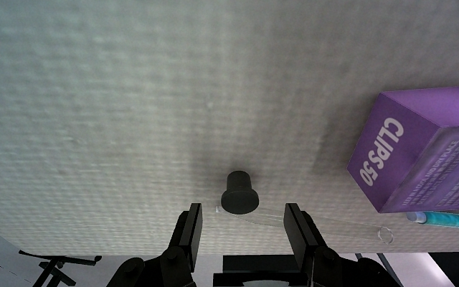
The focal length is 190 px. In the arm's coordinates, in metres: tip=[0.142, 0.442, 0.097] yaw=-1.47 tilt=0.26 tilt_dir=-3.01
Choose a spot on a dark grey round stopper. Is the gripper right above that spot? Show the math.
Dark grey round stopper: at (241, 204)
Spot straight below the gripper: (242, 202)
Error right in the image ≈ -0.001 m
Error up in the image ≈ -0.003 m
Image right, in the arm's axes = (cos(yaw), sin(yaw)) = (cos(-1.47), sin(-1.47)) = (0.101, -0.995)
Image up, in the arm's axes = (-sin(yaw), cos(yaw)) = (0.995, 0.101)
Move = error right × image right + error up × image up = -0.001 × (0.101, -0.995) + (-0.003) × (0.995, 0.101) = (-0.003, 0.001) m
New position = tip + move = (0.142, 0.442) + (-0.003, 0.001) = (0.139, 0.443) m
Length of the move = √((-0.003)² + 0.001²) = 0.003 m
Lined up (within 0.02 m)? 0.003 < 0.02, so yes
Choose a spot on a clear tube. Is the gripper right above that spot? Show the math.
Clear tube: at (379, 232)
Spot straight below the gripper: (242, 202)
Error right in the image ≈ 0.156 m
Error up in the image ≈ -0.079 m
Image right, in the arm's axes = (cos(yaw), sin(yaw)) = (cos(-1.47), sin(-1.47)) = (0.101, -0.995)
Image up, in the arm's axes = (-sin(yaw), cos(yaw)) = (0.995, 0.101)
Move = error right × image right + error up × image up = 0.156 × (0.101, -0.995) + (-0.079) × (0.995, 0.101) = (-0.063, -0.163) m
New position = tip + move = (0.142, 0.442) + (-0.063, -0.163) = (0.079, 0.279) m
Length of the move = √((-0.063)² + (-0.163)²) = 0.175 m
Lined up (within 0.02 m)? 0.175 ≥ 0.02, so no
